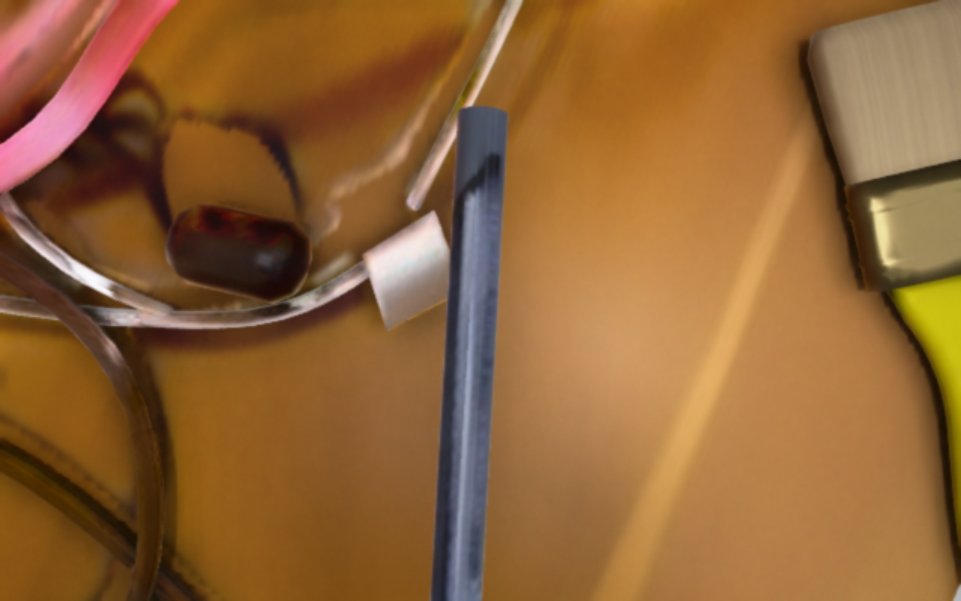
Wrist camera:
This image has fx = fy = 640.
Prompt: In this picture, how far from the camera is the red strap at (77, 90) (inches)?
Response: 5.5

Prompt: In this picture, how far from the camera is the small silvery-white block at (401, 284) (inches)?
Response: 6.3

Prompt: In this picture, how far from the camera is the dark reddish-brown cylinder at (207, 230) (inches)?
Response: 6.0

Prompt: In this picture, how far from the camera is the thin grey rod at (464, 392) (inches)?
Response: 3.4

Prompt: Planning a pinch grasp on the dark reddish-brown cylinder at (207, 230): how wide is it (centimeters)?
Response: 2.1

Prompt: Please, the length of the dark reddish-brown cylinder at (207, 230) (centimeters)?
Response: 3.3

